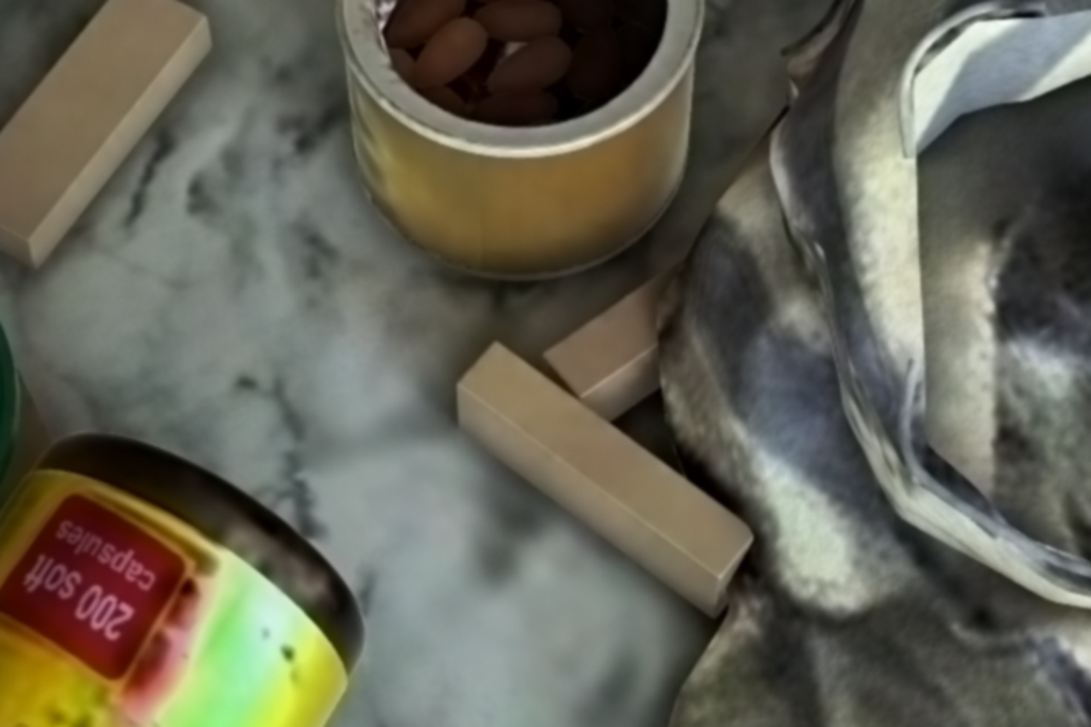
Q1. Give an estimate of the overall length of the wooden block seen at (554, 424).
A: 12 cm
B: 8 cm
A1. B

